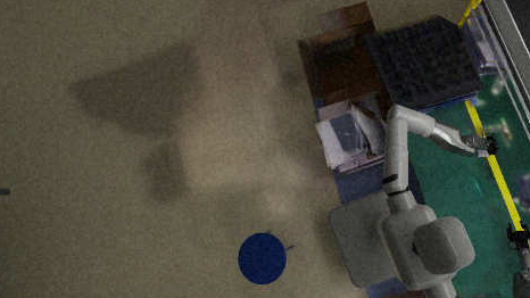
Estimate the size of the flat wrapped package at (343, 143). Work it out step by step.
Physical size ≈ 26.0 cm
Endpoints: (335, 116), (348, 159)
Size in pixels = √((348 − 335)² + (159 − 116)²) = 45 px
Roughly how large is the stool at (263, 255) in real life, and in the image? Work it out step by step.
Physical size ≈ 27.9 cm
Endpoints: (248, 279), (276, 237)
Size in pixels = √((276 − 248)² + (279 − 237)²) = 50 px
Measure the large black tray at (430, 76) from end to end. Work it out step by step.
Physical size ≈ 46.8 cm
Endpoints: (377, 76), (468, 49)
Size in pixels = √((468 − 377)² + (76 − 49)²) = 95 px
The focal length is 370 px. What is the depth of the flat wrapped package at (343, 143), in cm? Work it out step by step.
Depth = focal length × physical size ÷ size in pixels = 370 × 26.0 ÷ 45 = 213.8 cm
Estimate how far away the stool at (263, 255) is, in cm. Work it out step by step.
Depth = focal length × physical size ÷ size in pixels = 370 × 27.9 ÷ 50 = 206.5 cm
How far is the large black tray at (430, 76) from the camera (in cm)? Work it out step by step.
Depth = focal length × physical size ÷ size in pixels = 370 × 46.8 ÷ 95 = 182.3 cm
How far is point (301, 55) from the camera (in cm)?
245.0
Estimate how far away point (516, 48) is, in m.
1.07
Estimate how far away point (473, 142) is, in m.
1.51
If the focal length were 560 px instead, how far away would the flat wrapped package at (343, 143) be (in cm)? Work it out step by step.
Depth = focal length × physical size ÷ size in pixels = 560 × 26.0 ÷ 45 = 323.6 cm
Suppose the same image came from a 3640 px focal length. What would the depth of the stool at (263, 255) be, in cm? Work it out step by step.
Depth = focal length × physical size ÷ size in pixels = 3640 × 27.9 ÷ 50 = 2031.1 cm
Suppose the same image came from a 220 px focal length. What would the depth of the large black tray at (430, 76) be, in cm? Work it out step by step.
Depth = focal length × physical size ÷ size in pixels = 220 × 46.8 ÷ 95 = 108.4 cm
